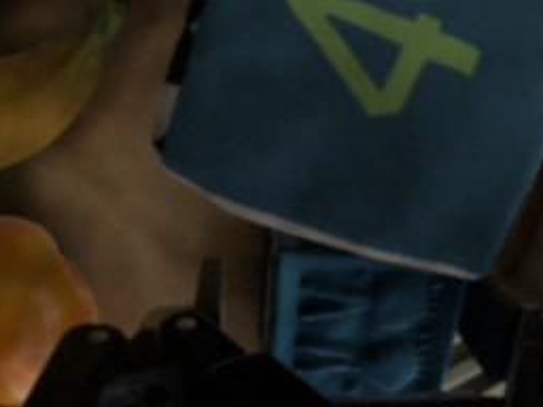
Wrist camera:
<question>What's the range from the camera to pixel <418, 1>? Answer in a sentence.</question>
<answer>Looking through the camera, pixel <418, 1> is about 99 millimetres away.</answer>
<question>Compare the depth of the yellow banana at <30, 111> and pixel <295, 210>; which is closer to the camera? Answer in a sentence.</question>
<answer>When the yellow banana at <30, 111> and pixel <295, 210> are compared by distance to the camera, the closer is pixel <295, 210>.</answer>
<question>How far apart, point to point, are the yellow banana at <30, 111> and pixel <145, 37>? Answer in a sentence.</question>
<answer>A string stretched from the yellow banana at <30, 111> to pixel <145, 37> would measure 46 millimetres.</answer>
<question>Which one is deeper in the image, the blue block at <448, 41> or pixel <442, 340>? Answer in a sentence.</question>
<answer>Of pixel <442, 340> and the blue block at <448, 41>, the one with the larger depth is pixel <442, 340>.</answer>
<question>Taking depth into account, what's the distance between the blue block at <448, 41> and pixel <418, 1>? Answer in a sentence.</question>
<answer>Taking depth into account, the blue block at <448, 41> and pixel <418, 1> are 10 millimetres apart.</answer>
